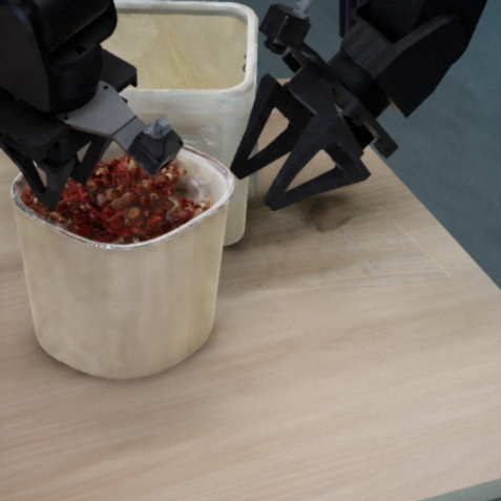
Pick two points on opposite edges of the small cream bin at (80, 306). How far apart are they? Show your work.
True size: about 14.1 cm
Edge pixels: (27, 289), (217, 290)
Size in pixels = sqrt((217 - 27)^2 + (290 - 289)^2) = 190 px
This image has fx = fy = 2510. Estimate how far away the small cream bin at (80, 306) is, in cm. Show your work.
Depth = focal length * true size / size in pixels = 2510 * 14.1 / 190 = 186.3 cm
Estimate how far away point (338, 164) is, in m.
1.88
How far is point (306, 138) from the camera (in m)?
1.86
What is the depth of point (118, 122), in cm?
168.5
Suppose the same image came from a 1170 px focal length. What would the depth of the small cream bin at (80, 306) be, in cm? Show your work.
Depth = focal length * true size / size in pixels = 1170 * 14.1 / 190 = 86.8 cm
